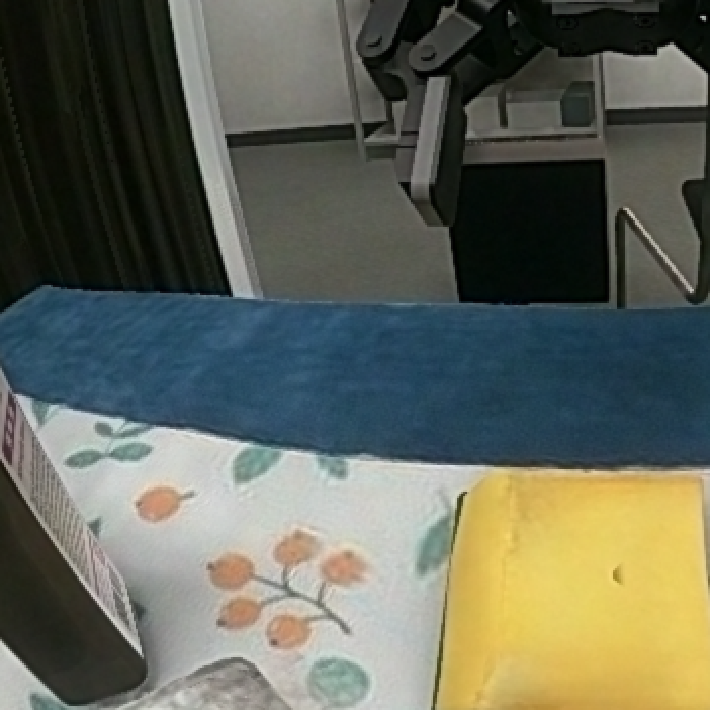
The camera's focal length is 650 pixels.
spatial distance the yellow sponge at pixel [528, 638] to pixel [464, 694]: 1.0in
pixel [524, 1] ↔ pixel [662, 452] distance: 7.9in
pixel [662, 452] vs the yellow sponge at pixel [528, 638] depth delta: 3.5in
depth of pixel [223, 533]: 11.2in
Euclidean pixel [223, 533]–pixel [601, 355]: 8.4in
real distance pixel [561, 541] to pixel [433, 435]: 4.6in
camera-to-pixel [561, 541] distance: 8.0in
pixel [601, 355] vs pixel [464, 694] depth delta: 6.4in
